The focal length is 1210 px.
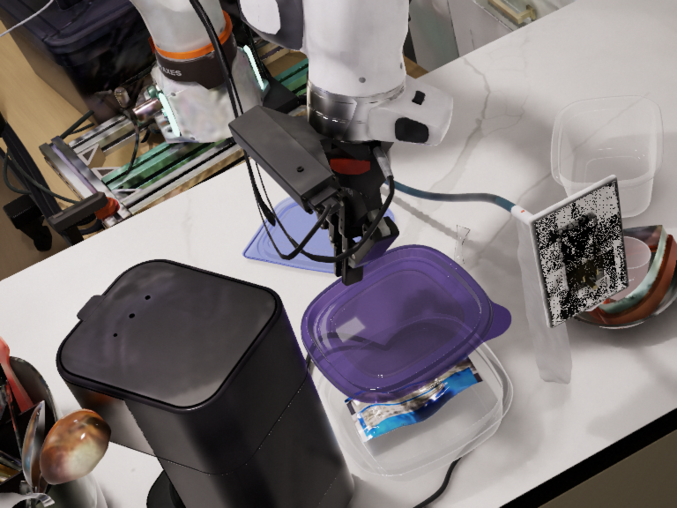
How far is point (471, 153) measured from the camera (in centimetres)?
145.3

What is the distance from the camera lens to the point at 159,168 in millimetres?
1867

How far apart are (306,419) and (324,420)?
35 mm

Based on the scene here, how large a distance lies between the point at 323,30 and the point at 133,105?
1018mm

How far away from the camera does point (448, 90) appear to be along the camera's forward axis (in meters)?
1.555

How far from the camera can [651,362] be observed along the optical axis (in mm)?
1160

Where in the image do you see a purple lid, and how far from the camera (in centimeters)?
(445, 309), 115.2 centimeters

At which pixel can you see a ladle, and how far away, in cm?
[63, 454], 94.0 cm

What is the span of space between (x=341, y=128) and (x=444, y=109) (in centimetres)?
9.4

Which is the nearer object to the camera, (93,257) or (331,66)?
(331,66)

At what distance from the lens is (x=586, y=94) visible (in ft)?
4.857

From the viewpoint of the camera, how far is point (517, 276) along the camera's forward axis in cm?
128.7

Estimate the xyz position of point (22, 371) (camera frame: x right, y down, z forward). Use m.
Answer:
(-0.303, 0.113, 1.159)

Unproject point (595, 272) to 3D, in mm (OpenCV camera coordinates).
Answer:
(202, 14, 952)

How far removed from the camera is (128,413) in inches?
37.76

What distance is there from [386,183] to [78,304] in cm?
39.2

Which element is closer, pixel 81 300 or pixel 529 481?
pixel 529 481

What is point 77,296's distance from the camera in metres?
1.437

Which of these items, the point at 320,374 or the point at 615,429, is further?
the point at 320,374
